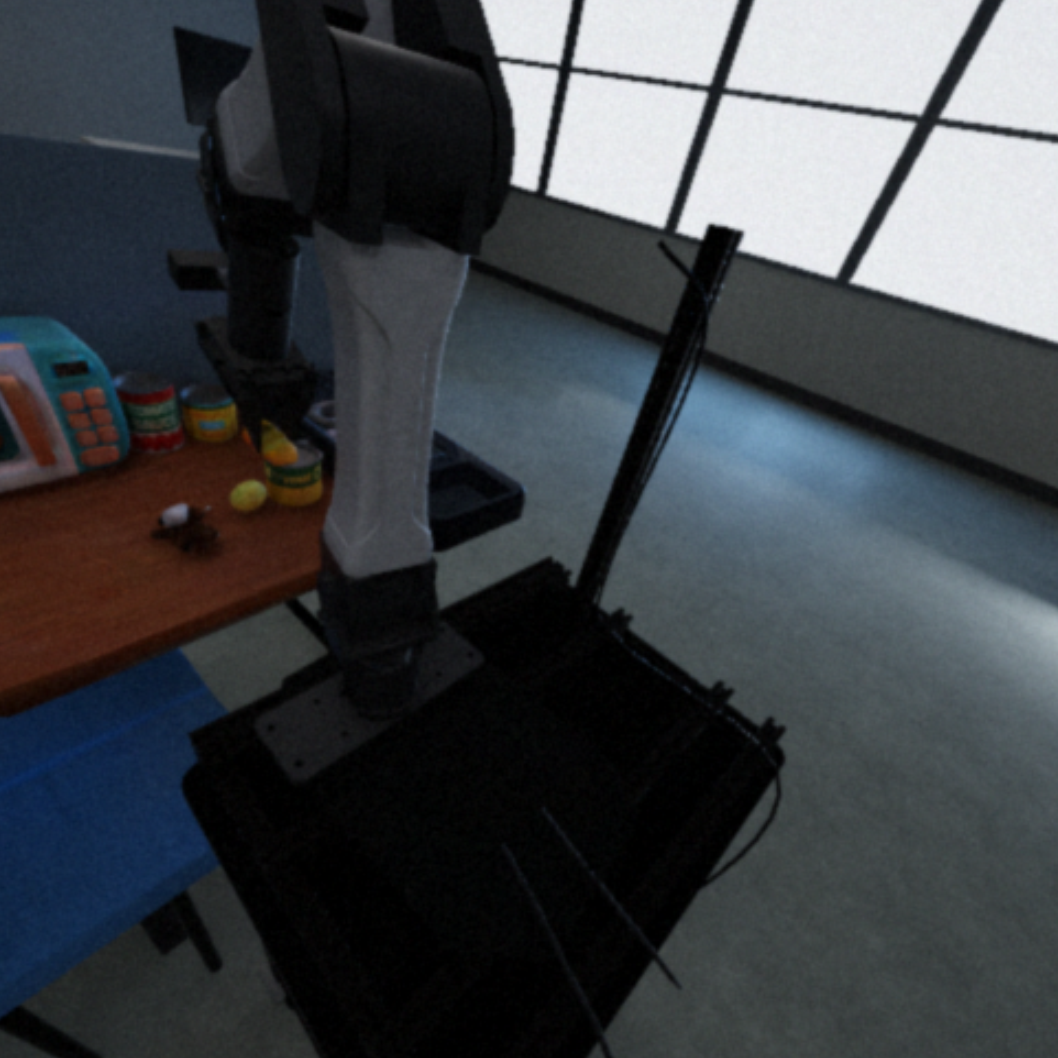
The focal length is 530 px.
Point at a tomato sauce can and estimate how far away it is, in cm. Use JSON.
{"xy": [150, 427], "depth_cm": 67.6}
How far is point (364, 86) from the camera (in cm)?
20.1
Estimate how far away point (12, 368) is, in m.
0.530
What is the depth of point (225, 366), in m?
0.527
